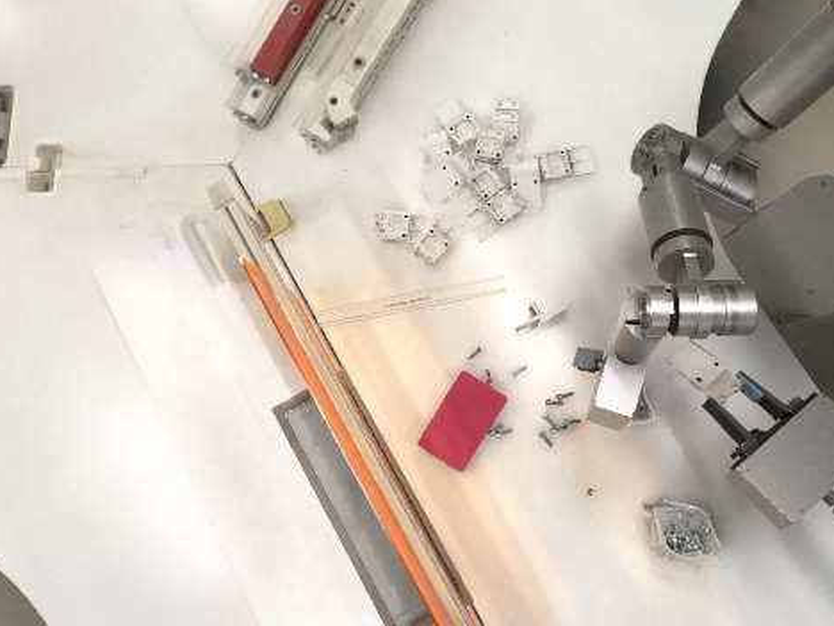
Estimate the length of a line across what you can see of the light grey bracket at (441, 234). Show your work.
Actual size: about 8.4 cm
Edge pixels: (424, 255), (457, 218)
Size in pixels = sqrt((457 - 424)^2 + (255 - 218)^2) = 50 px
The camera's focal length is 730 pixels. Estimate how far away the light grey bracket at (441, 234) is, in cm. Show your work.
Distance from the camera = focal length * actual size / size in pixels = 730 * 8.4 / 50 = 122.6 cm
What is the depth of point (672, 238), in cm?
75.1
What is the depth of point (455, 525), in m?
1.111
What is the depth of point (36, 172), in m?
1.283
